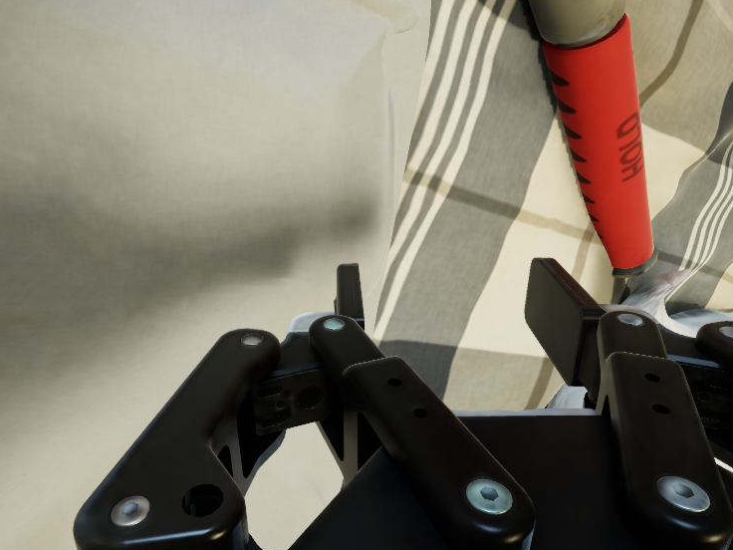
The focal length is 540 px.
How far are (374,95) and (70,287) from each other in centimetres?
12.0

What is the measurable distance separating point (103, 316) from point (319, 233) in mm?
79

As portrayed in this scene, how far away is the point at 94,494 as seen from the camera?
7.6 cm

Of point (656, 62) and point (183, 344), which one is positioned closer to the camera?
point (183, 344)

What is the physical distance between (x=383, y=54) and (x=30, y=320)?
0.14 metres

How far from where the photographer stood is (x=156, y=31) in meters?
0.14

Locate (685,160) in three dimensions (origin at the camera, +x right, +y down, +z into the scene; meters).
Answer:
(0.204, -0.074, 0.369)

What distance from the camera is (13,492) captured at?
6.16 inches

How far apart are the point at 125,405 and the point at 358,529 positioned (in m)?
0.12

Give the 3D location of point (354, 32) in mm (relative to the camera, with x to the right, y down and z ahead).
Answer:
(-5, -80, 178)

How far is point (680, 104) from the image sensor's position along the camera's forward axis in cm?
34.9

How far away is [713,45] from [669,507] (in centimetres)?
35.8

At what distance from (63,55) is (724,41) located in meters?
0.38

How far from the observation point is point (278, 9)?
0.16 meters

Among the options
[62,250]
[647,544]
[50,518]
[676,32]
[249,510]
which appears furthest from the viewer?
[676,32]

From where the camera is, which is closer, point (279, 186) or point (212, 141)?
point (212, 141)

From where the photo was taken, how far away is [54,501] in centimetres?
16.7

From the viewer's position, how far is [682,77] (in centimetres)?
33.5

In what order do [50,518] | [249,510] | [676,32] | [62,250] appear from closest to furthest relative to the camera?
[62,250]
[50,518]
[249,510]
[676,32]

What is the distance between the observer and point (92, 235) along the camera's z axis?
0.473 ft

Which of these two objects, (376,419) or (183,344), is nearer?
(376,419)

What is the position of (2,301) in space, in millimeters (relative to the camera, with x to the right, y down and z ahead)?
(-97, 7, 135)

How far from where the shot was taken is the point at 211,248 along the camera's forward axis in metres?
0.17
